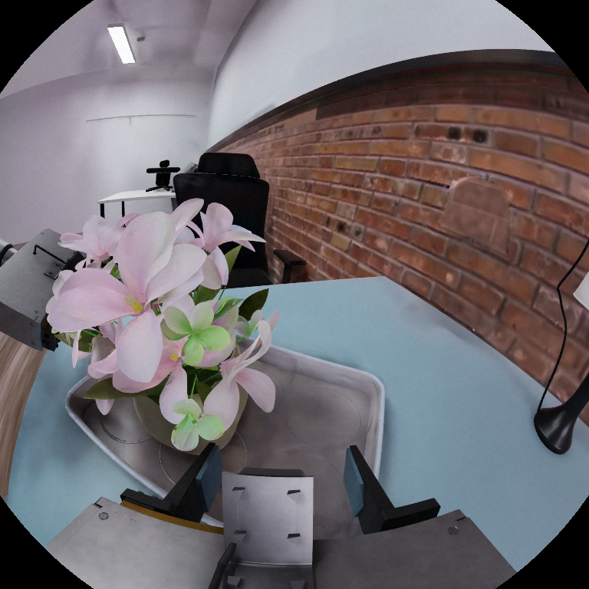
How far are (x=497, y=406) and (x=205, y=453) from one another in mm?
400

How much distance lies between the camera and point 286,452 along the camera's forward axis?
202 mm

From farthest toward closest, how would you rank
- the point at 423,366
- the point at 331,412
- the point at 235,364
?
the point at 423,366 → the point at 331,412 → the point at 235,364

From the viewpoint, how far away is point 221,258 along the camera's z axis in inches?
7.10

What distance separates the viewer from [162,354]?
129mm

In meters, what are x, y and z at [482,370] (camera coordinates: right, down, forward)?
(0.339, 0.137, 0.337)

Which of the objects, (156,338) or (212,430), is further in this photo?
(212,430)

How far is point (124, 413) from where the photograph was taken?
0.198 meters

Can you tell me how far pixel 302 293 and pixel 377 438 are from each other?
35.8cm

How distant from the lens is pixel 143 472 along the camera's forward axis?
14.9 cm

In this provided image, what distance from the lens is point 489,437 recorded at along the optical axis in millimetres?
211

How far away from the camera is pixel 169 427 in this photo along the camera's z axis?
0.158 meters

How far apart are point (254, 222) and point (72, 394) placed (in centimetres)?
122.9

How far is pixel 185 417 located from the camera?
92mm

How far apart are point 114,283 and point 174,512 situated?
10.4cm

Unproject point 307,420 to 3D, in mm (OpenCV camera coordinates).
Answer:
(14, 136, 241)

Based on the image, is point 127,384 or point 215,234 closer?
point 127,384
